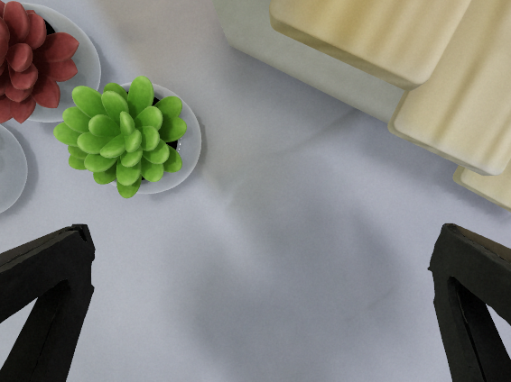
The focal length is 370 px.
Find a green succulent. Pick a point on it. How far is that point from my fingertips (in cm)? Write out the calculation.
Where the fingertips would meet: at (261, 244), depth ≈ 9.6 cm
Green succulent: at (149, 150), depth ≈ 18.5 cm
Forward = object depth - fingertip depth = 18.5 - 9.6 = 8.9 cm
Right of the fingertips ≈ -6.0 cm
Down from the fingertips ≈ -3.7 cm
Straight-line distance = √(forward² + right² + down²) = √(8.9² + (-6.0)² + (-3.7)²) = 11.4 cm
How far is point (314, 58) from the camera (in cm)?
18.2
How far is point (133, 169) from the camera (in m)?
0.183
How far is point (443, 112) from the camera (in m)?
0.147
